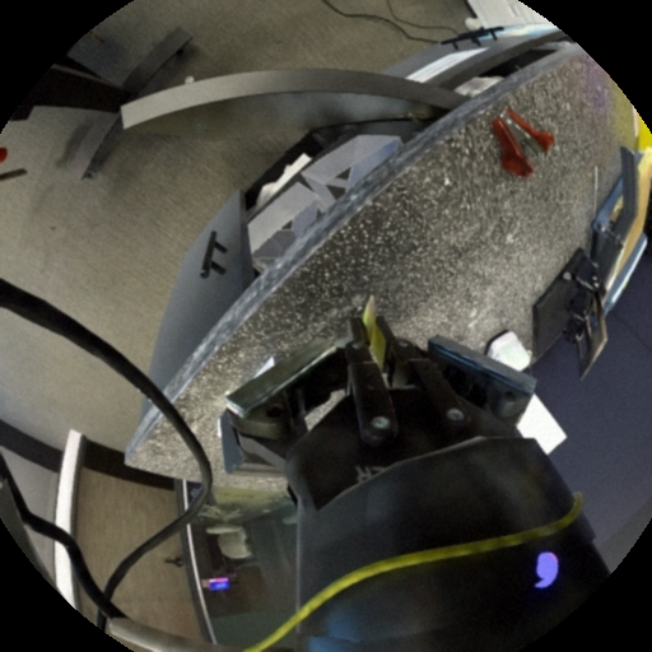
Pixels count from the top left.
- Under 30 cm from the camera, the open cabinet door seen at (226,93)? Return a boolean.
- true
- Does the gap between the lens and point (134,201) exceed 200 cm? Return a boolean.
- false
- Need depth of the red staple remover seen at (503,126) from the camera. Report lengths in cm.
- 12.3 cm from the camera.
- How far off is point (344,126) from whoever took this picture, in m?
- 0.447 m from the camera.
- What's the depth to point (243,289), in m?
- 0.250 m.
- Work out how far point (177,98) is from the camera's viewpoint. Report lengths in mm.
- Approximately 104 mm.
